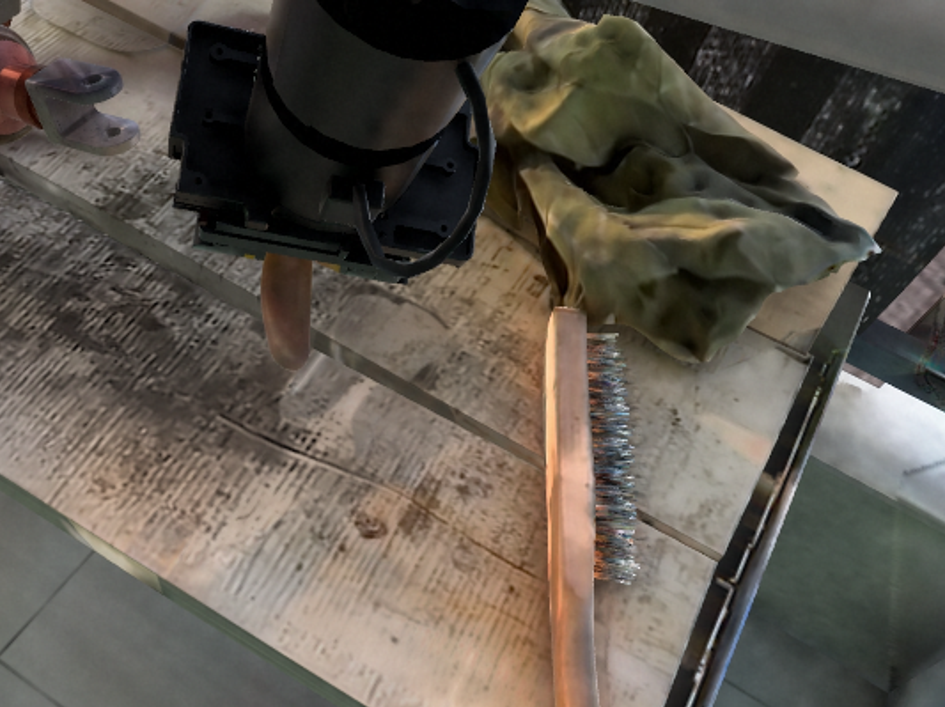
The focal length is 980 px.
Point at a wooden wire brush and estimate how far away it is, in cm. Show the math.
Location: (561, 362)
Endpoints: (546, 508), (634, 505)
Size in the image = √((634 - 546)² + (508 - 505)²) = 88 px
True size ≈ 3.9 cm
Depth = focal length · true size / size in the image = 980 · 3.9 / 88 = 43.4 cm
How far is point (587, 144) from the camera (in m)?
0.51
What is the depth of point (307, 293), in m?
0.39
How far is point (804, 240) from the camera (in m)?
0.48
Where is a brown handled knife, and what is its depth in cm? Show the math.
Location: (281, 282)
Endpoints: (262, 310), (309, 310)
Size in the image = 309 - 262 = 47 px
True size ≈ 1.8 cm
Depth = focal length · true size / size in the image = 980 · 1.8 / 47 = 37.5 cm
